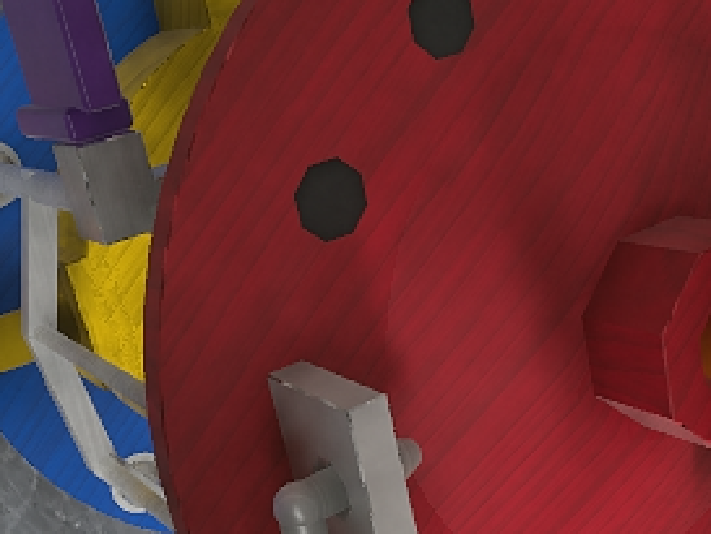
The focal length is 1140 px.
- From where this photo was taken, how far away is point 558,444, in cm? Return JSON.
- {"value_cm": 17.7}
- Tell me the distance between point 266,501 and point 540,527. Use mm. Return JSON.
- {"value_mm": 50}
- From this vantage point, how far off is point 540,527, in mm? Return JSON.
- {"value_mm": 183}
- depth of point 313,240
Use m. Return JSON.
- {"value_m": 0.158}
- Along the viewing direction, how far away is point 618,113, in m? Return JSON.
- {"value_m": 0.178}
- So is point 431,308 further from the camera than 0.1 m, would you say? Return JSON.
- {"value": true}
